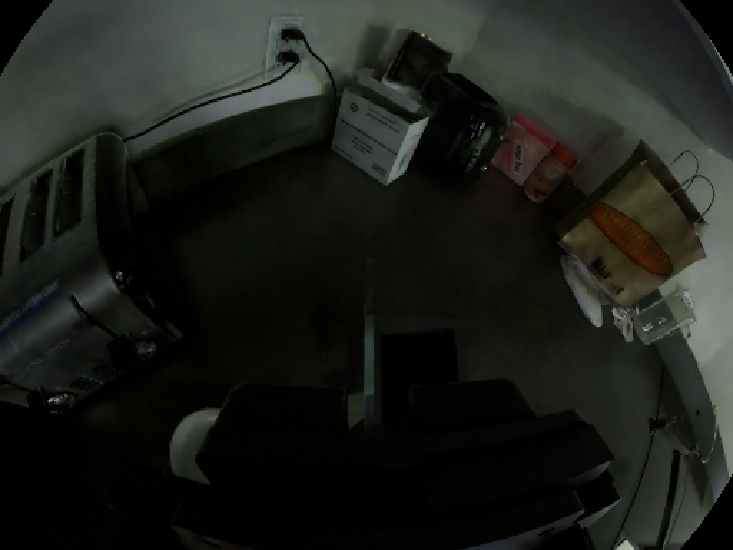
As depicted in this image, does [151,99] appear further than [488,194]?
No

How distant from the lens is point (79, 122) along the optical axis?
196mm

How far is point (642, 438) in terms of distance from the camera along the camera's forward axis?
0.373 metres

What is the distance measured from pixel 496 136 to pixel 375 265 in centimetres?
35.0

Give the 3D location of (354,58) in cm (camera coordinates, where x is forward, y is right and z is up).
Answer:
(44.3, -2.3, 41.7)

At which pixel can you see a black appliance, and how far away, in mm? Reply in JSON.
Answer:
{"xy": [448, 151], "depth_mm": 505}

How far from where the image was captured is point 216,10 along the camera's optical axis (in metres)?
0.222

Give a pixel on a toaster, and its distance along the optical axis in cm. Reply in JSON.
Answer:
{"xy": [65, 298], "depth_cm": 13.3}

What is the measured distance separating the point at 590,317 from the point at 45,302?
2.716 feet

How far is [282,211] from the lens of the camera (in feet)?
1.437

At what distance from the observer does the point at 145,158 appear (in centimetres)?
30.5

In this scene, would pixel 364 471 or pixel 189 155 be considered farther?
pixel 189 155

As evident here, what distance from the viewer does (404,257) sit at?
450 millimetres

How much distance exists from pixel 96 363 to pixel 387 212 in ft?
1.567

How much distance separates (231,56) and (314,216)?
0.290 meters

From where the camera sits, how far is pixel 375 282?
0.413m

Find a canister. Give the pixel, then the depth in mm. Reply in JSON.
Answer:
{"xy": [566, 159], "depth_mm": 526}

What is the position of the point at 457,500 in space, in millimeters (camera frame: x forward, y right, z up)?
(25, 11, -26)

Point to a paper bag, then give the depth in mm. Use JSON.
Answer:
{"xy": [666, 229], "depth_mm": 324}

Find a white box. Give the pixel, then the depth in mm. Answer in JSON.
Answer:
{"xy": [378, 141], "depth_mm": 466}

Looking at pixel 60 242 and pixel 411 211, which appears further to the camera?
pixel 411 211

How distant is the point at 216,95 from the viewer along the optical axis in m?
0.336
